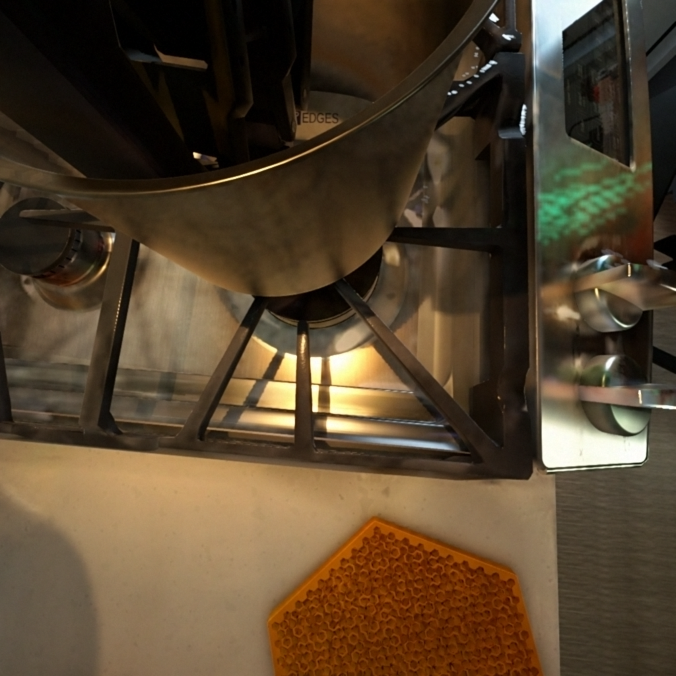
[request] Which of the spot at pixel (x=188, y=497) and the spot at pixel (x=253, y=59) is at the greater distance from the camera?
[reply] the spot at pixel (x=188, y=497)
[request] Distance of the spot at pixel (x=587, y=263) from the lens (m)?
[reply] 0.168 m
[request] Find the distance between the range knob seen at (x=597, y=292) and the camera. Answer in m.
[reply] 0.156 m
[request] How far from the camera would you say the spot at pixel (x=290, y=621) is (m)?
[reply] 0.168 m
